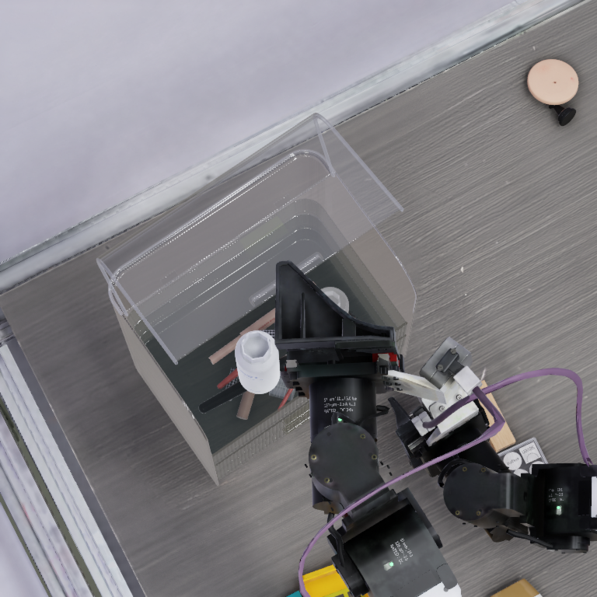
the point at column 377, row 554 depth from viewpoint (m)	1.9
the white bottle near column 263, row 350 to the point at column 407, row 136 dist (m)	0.4
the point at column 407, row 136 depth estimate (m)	2.6
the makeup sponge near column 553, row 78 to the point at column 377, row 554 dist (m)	0.8
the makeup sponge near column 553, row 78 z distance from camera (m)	2.6
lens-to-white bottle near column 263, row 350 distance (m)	2.3
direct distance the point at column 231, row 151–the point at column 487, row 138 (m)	0.3
